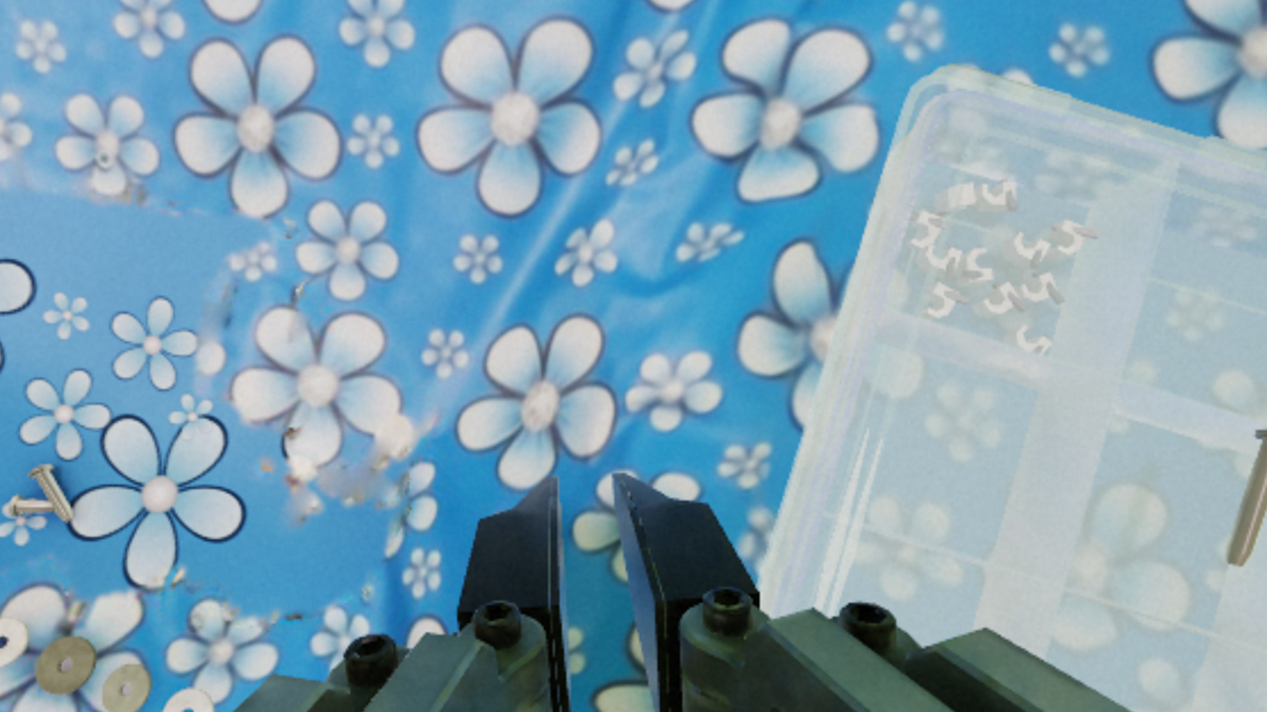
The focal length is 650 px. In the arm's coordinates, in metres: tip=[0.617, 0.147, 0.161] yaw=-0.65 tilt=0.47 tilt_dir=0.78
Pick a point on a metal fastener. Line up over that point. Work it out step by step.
Metal fastener: pixel (1265, 469)
Going straight down, the gripper lands at: (566, 502)
Gap right in the picture ≈ 0.171 m
Gap up in the picture ≈ -0.008 m, ignoring height (the point only appears above the landing spot because of the viewpoint)
Picture right, in the arm's axes = (cos(yaw), sin(yaw)) = (cos(-0.65), sin(-0.65)) = (0.796, -0.605)
Picture up, in the arm's axes = (-sin(yaw), cos(yaw)) = (0.605, 0.796)
Move = gap right × picture right + gap up × picture up = 0.171 × (0.796, -0.605) + (-0.008) × (0.605, 0.796) = (0.131, -0.110) m
Target = tip + move = (0.617, 0.147) + (0.131, -0.110) = (0.748, 0.037) m
Distance to move = √(0.131² + (-0.110)²) = 0.171 m
Lined up before moving (within 0.02 m)? 0.171 ≥ 0.02, so no
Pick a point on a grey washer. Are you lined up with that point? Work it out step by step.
Grey washer: pixel (135, 697)
Going straight down, the gripper lands at: (566, 502)
Gap right in the picture ≈ -0.154 m
Gap up in the picture ≈ -0.055 m
Picture right, in the arm's axes = (cos(yaw), sin(yaw)) = (cos(-0.65), sin(-0.65)) = (0.796, -0.605)
Picture up, in the arm's axes = (-sin(yaw), cos(yaw)) = (0.605, 0.796)
Move = gap right × picture right + gap up × picture up = -0.154 × (0.796, -0.605) + (-0.055) × (0.605, 0.796) = (-0.156, 0.049) m
Target = tip + move = (0.617, 0.147) + (-0.156, 0.049) = (0.461, 0.196) m
Distance to move = √((-0.156)² + 0.049²) = 0.164 m
Lined up (within 0.02 m)? 0.164 ≥ 0.02, so no
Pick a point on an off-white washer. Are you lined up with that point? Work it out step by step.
Off-white washer: pixel (196, 697)
Going straight down, the gripper lands at: (566, 502)
Gap right in the picture ≈ -0.133 m
Gap up in the picture ≈ -0.057 m
Picture right, in the arm's axes = (cos(yaw), sin(yaw)) = (cos(-0.65), sin(-0.65)) = (0.796, -0.605)
Picture up, in the arm's axes = (-sin(yaw), cos(yaw)) = (0.605, 0.796)
Move = gap right × picture right + gap up × picture up = -0.133 × (0.796, -0.605) + (-0.057) × (0.605, 0.796) = (-0.140, 0.035) m
Target = tip + move = (0.617, 0.147) + (-0.140, 0.035) = (0.477, 0.182) m
Distance to move = √((-0.140)² + 0.035²) = 0.144 m
Lined up (within 0.02 m)? 0.144 ≥ 0.02, so no
